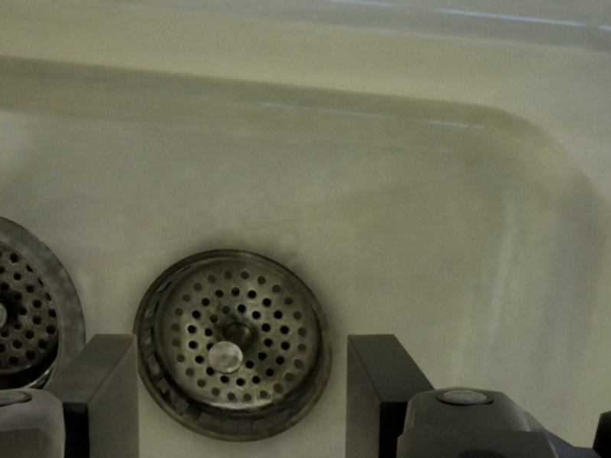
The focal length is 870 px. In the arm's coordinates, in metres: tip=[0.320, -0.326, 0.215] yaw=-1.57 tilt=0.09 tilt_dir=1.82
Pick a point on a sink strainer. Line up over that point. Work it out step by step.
Sink strainer: at (233, 354)
Going straight down, the gripper lands at: (297, 228)
Offset right in the image ≈ -0.023 m
Offset up in the image ≈ -0.046 m
Image right, in the arm's axes = (cos(yaw), sin(yaw)) = (cos(-1.57), sin(-1.57)) = (0.001, -1.000)
Image up, in the arm's axes = (-sin(yaw), cos(yaw)) = (1.000, 0.001)
Move = offset right × image right + offset up × image up = -0.023 × (0.001, -1.000) + (-0.046) × (1.000, 0.001) = (-0.046, 0.023) m
Target = tip + move = (0.320, -0.326) + (-0.046, 0.023) = (0.274, -0.303) m
Distance to move = √((-0.046)² + 0.023²) = 0.051 m
Lined up already (within 0.02 m)? 0.051 ≥ 0.02, so no
